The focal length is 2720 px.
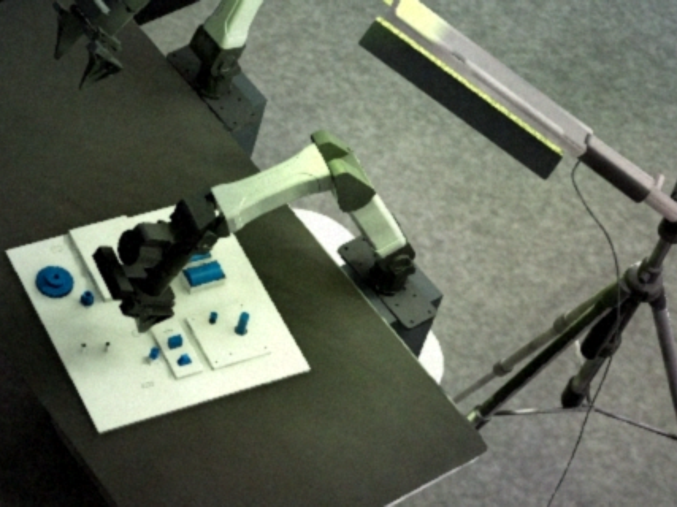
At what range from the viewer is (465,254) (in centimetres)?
584.9

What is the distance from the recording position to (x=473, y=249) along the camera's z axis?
5.861m

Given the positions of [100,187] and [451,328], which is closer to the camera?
[100,187]

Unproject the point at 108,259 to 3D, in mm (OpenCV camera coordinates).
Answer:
(-360, 9, 4262)

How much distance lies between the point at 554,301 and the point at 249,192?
5.589 ft

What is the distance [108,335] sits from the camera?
4.459 metres

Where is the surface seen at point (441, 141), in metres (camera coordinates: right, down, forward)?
(0.228, -0.248, 6.034)

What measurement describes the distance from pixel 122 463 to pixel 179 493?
103 mm

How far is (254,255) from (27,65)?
0.547m

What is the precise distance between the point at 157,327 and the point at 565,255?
1633mm

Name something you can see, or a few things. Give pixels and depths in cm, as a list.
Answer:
- light stand (519,100): 406.5 cm

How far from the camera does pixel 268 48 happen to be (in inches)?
240.17

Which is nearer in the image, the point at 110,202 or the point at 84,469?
the point at 110,202

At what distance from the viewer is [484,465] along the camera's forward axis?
5.517 meters

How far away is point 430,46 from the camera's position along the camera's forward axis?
13.230 feet

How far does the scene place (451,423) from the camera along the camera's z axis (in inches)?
177.14

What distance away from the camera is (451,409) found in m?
4.517

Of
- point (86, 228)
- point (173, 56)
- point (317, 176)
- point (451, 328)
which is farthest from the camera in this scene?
point (451, 328)
